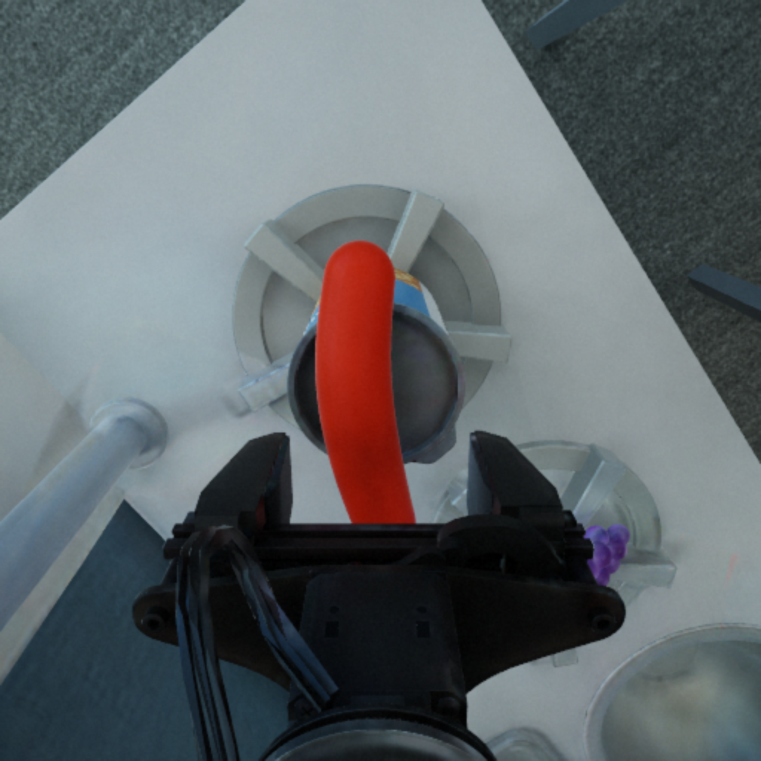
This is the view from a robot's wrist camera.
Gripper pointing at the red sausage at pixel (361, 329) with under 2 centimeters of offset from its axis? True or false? false
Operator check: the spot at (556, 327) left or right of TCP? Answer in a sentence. Horizontally, the spot at (556, 327) is offset from the gripper to the right.
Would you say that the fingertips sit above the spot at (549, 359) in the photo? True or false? False.
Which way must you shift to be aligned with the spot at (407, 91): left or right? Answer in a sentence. To line up with the spot at (407, 91), the gripper must shift right.
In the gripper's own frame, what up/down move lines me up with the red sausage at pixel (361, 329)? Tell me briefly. The gripper should go 3.8 centimeters up.
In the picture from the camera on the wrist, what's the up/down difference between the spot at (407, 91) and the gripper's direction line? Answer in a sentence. Relative to where the jaws point in the wrist view, the spot at (407, 91) is 11.2 centimeters up.
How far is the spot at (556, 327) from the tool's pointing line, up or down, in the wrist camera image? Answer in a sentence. The gripper-frame vertical offset from the gripper line to the spot at (556, 327) comes out to 0.4 centimeters up.
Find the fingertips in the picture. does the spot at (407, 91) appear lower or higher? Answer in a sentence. In the picture, the spot at (407, 91) appears higher than the fingertips.
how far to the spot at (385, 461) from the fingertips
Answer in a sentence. The distance separating the spot at (385, 461) from the fingertips is 1.7 centimeters.
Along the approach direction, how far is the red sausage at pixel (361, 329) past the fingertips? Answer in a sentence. Counting only the direction the gripper points, the red sausage at pixel (361, 329) is ahead of the jaw tips by 1.5 centimeters.
